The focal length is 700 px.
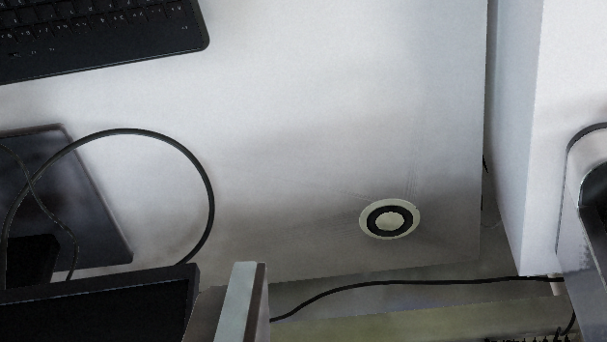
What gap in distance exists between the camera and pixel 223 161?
84.6 centimetres

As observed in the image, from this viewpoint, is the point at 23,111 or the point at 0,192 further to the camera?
the point at 0,192

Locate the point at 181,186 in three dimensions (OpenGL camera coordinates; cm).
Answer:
(-15.1, -2.0, -87.6)

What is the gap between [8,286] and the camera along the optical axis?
85.8 cm

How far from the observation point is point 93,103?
78.3cm

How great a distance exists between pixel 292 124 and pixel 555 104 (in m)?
0.30

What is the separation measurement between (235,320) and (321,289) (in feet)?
3.02

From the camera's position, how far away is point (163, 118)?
798mm

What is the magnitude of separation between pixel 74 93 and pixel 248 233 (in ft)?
0.96

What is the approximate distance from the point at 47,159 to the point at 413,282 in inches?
17.67

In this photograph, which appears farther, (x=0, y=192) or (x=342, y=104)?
(x=0, y=192)

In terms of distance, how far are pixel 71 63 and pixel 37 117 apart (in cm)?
11.8

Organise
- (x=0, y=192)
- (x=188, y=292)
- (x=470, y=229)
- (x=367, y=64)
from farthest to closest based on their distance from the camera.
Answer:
(x=470, y=229)
(x=0, y=192)
(x=367, y=64)
(x=188, y=292)

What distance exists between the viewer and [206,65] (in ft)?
2.45

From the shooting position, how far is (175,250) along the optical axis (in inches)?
37.88

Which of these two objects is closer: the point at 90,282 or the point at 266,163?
the point at 90,282

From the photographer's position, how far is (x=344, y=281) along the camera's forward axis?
1.04m

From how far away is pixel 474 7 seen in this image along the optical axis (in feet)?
2.30

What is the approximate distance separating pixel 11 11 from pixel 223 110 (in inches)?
9.29

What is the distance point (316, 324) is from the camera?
2.995 feet

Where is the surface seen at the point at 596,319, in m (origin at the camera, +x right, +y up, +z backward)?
(0.262, -0.132, -0.623)

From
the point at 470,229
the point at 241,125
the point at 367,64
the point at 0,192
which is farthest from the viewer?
the point at 470,229

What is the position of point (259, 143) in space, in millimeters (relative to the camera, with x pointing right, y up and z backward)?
(-52, 32, -826)
